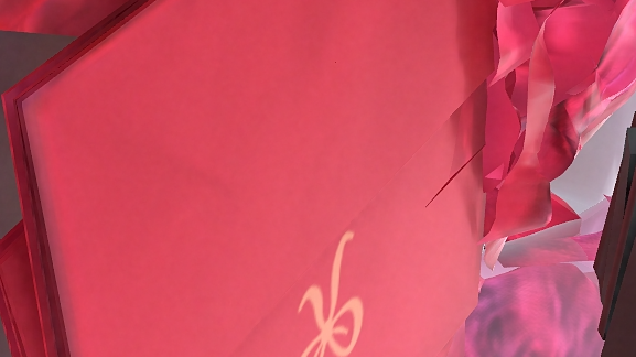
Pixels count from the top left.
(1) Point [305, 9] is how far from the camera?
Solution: ~200 mm
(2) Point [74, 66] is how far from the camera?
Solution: ~153 mm
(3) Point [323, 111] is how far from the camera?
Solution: ~214 mm
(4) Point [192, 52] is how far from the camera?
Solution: ~175 mm
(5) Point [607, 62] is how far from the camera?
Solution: ~272 mm
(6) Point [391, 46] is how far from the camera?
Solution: ~230 mm
